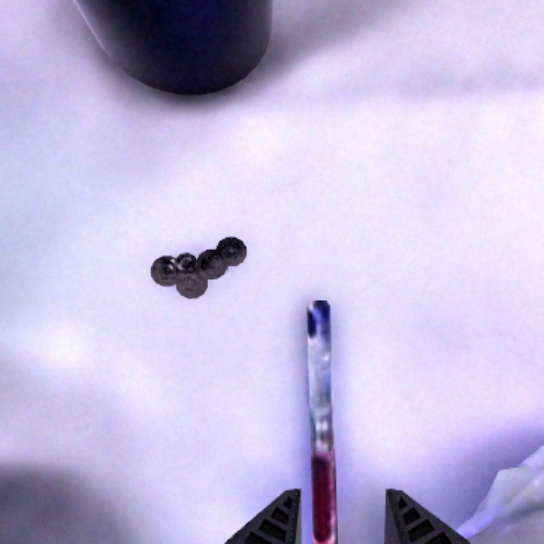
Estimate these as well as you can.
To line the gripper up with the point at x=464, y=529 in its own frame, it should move 1.6 in right and 0.5 in down.
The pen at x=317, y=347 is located 2.1 in from the end effector's fingertips.
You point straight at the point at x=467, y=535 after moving 1.7 in right and 0.6 in down.
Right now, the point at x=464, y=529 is 1.8 in from the gripper tips.
